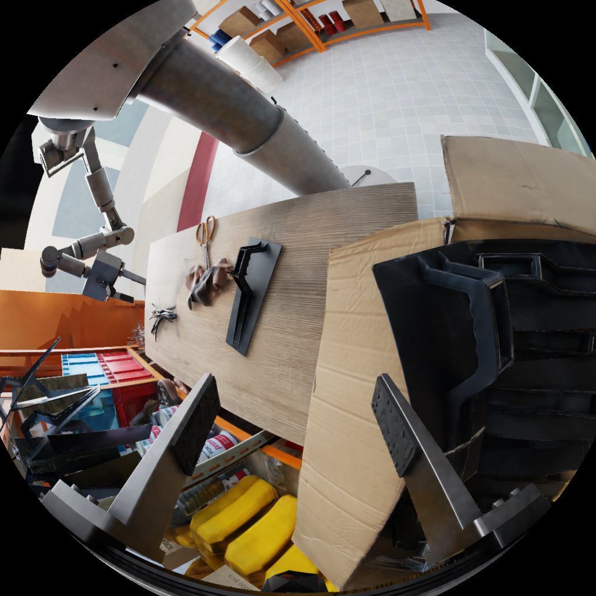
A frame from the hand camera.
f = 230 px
1. please estimate depth for the black ribbed panel at x=450, y=354
I need it in inches. Number only.
6.7
2. Along the viewing direction, how far away is the brown cloth rags at x=199, y=283? I need it in inches. Number only.
26.1
3. Please report the distance between the lens and the spot at pixel x=539, y=366. I need it in inches. Number only.
6.0
4. What is the depth value of the spot at pixel x=391, y=100? I need it in inches. Number only.
40.7
5. distance the brown cloth rags at x=199, y=283 and the black ribbed panel at x=450, y=354
I need it in inches. Number only.
26.5
6. Quick one: depth of the spot at pixel x=224, y=130? I need it in inches. Number only.
13.3
